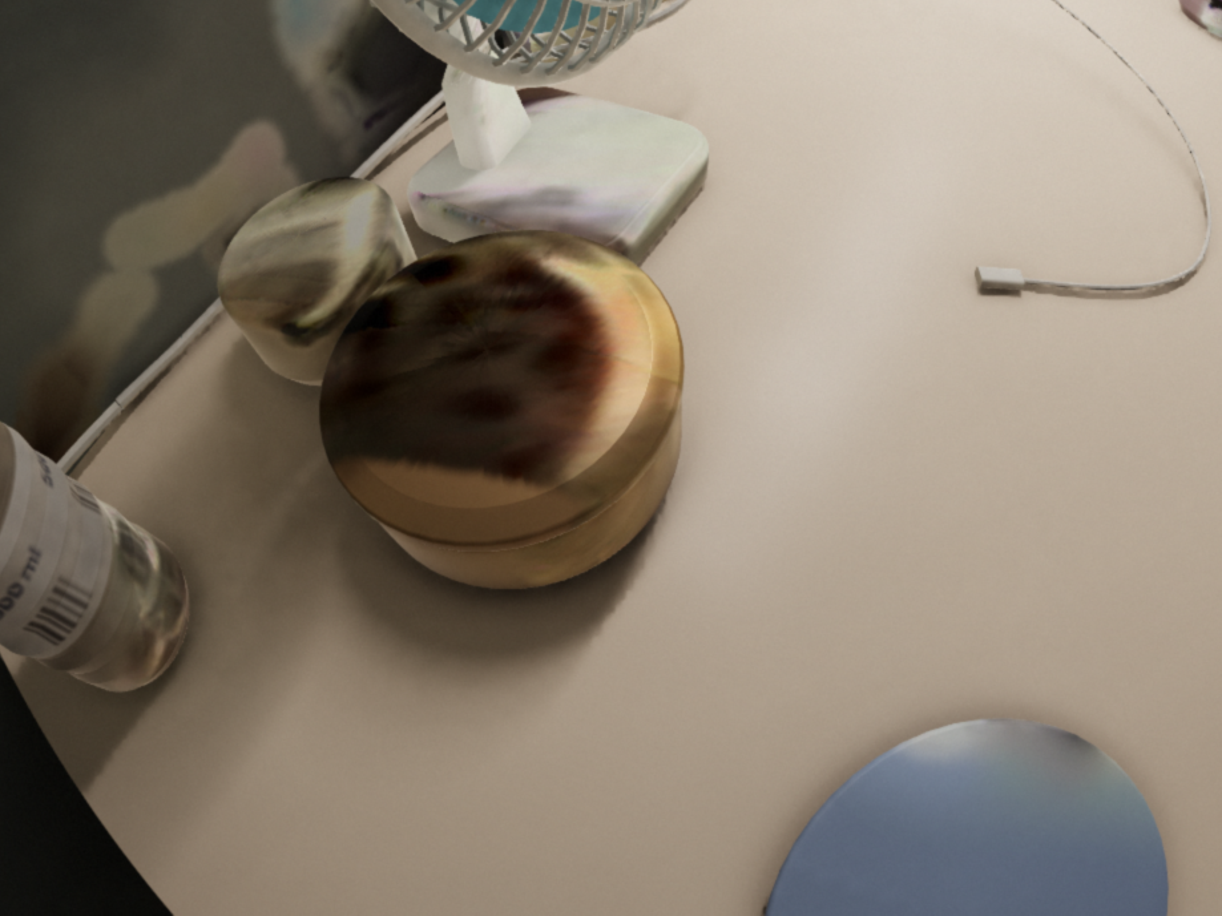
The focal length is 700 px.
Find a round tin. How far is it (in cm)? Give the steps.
Position in the image: (528, 372)
Opposite edges: (335, 474), (670, 306)
Span in pixels = sqrt((670 - 335)^2 + (474 - 306)^2) = 375 px
True span ≈ 12.0 cm
Distance = focal length * true span / span in pixels = 700 * 12.0 / 375 = 22.4 cm
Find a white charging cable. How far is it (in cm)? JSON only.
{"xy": [991, 274], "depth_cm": 28.8}
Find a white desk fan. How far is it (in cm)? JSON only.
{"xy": [626, 204], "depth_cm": 29.3}
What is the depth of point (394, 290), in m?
0.236
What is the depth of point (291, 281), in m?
0.235
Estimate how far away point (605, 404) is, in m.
0.206
